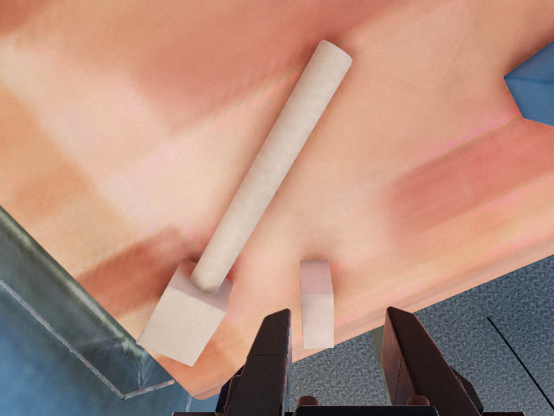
the surface at (x=539, y=408) or the white block at (x=310, y=274) nearer to camera
Reply in plain English.

The closer one is the white block at (x=310, y=274).

For this image, determine the depth of the beige wooden toy at (x=171, y=321). Reply in plain English.

Depth: 6.1 in.

What's the z-distance of the surface at (x=491, y=399) from the camera? Reply in plain English.

36.2 in.

Quick check: how far is the white block at (x=310, y=274) from the beige wooden toy at (x=171, y=321)? Reply in plain English.

Estimated: 2.4 in.

How far is the surface at (x=538, y=308) from me, looking through this camera? Reply in plain English.

Close to 31.5 in.

